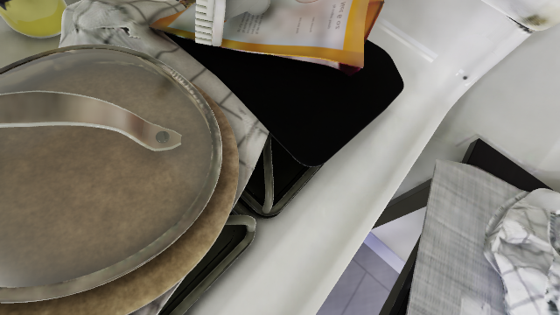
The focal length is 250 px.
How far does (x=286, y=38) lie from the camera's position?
8.58 inches

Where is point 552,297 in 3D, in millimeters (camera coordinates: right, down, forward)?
(375, 193, 350)

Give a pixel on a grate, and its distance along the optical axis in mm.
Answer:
[242,247], 199 mm

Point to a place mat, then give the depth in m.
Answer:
(466, 206), 0.433 m

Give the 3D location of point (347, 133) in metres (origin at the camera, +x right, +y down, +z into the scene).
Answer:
(0.059, -0.021, 0.223)

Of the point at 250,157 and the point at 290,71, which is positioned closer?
the point at 250,157

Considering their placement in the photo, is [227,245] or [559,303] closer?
[227,245]

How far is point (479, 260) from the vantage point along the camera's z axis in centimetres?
39.2

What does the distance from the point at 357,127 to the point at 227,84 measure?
12.1 cm

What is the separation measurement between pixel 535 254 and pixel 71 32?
2.015 feet

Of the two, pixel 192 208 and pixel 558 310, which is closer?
pixel 192 208

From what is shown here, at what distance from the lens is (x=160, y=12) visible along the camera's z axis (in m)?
0.239

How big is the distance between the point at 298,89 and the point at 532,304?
44.3 centimetres

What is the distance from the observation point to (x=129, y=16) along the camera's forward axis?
0.716 feet

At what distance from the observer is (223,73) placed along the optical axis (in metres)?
0.228

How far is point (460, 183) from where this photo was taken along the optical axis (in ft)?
1.488

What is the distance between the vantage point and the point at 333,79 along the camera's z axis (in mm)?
251

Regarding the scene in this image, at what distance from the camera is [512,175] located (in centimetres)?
49.0
